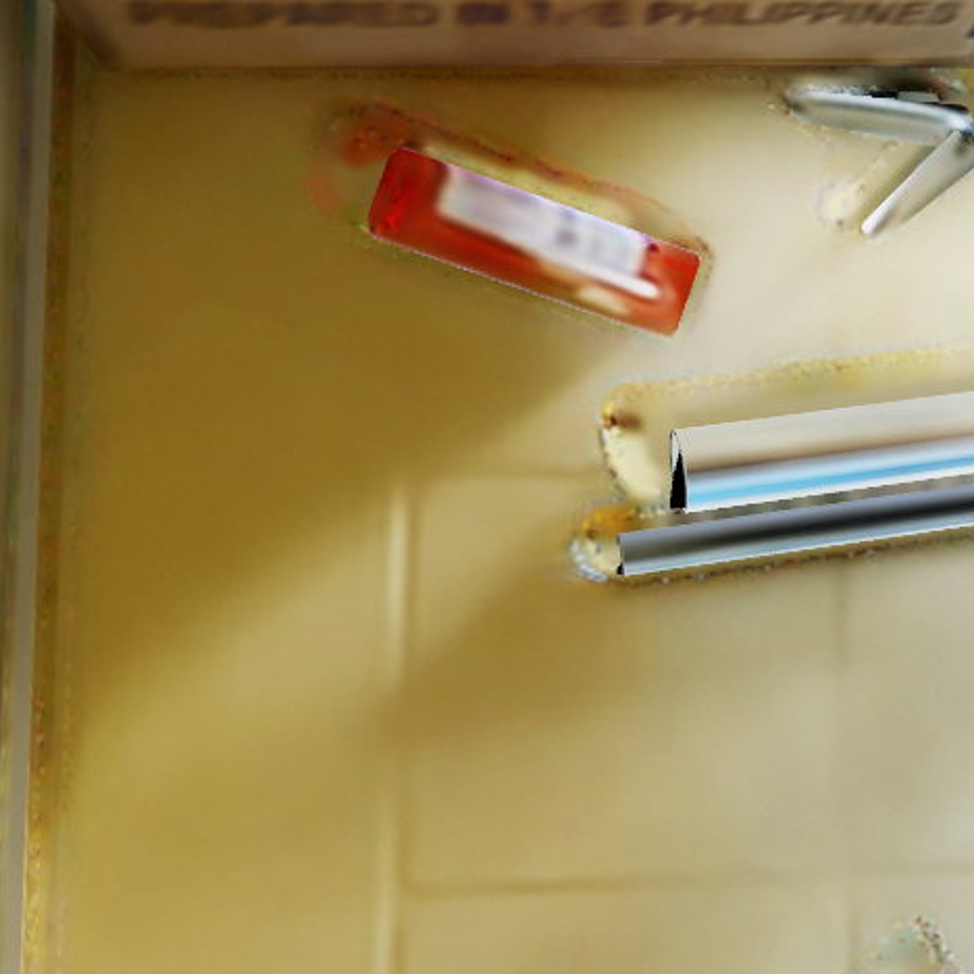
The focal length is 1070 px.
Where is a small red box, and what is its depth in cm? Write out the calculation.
Position in the image: (490, 227)
Edges: (377, 188), (688, 297)
Size in pixels = √((688 − 377)² + (297 − 188)²) = 330 px
Actual size ≈ 7.8 cm
Distance from the camera = focal length × actual size / size in pixels = 1070 × 7.8 / 330 = 25.3 cm
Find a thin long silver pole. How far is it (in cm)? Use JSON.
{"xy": [900, 515], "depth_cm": 26.4}
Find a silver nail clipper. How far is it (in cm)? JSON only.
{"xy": [904, 121], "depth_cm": 27.3}
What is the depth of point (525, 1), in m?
0.236
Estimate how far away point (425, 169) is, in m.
0.255
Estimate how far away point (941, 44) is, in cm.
26.7
